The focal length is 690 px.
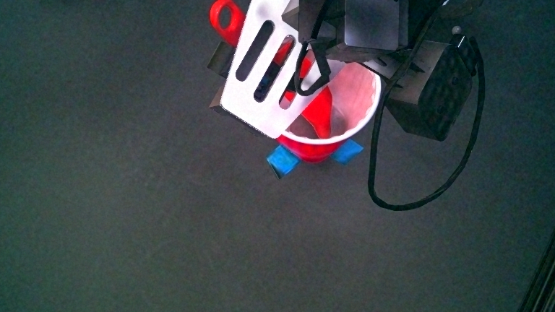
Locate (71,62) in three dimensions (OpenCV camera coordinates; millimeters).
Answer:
(-197, -90, 656)

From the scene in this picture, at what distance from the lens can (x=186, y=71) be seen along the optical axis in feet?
2.151

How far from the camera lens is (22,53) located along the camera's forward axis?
0.657 meters

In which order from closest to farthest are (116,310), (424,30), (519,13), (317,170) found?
(424,30) → (116,310) → (317,170) → (519,13)

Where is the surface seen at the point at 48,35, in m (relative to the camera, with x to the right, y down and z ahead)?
(-0.222, -0.116, 0.663)

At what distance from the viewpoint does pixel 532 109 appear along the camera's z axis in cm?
65.3

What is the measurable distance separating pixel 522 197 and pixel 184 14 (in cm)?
36.5

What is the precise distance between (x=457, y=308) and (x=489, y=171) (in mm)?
130

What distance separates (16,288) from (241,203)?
20.8 cm

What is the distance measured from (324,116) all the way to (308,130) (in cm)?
2.7

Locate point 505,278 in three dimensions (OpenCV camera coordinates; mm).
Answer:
(202, 109, 607)

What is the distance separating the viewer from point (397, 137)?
64.2cm

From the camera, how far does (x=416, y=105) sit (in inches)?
15.18

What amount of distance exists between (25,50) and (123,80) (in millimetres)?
100

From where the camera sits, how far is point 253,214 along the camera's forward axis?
24.34 inches

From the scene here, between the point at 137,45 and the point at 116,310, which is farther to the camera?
the point at 137,45

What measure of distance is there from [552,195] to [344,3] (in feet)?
1.296

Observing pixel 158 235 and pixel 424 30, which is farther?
pixel 158 235

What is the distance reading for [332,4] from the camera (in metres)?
0.327

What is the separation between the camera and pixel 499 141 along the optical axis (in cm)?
64.3

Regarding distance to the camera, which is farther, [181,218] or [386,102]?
[181,218]

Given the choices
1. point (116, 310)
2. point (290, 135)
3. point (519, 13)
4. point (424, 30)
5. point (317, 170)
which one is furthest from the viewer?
point (519, 13)

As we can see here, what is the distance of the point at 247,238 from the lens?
0.612 metres
